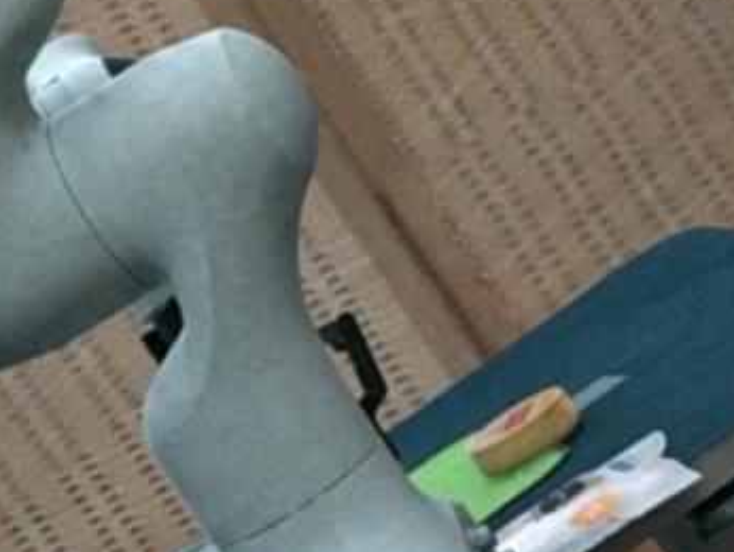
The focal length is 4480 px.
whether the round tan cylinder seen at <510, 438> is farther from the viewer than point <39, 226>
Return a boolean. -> True
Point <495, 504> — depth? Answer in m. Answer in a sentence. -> Along the camera's viewing axis, point <495, 504> is 2.94 meters out.
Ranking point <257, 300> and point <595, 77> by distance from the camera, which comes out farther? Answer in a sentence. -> Between point <257, 300> and point <595, 77>, the greater distance from the camera belongs to point <595, 77>.
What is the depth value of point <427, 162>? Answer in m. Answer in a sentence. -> The depth of point <427, 162> is 3.80 meters.
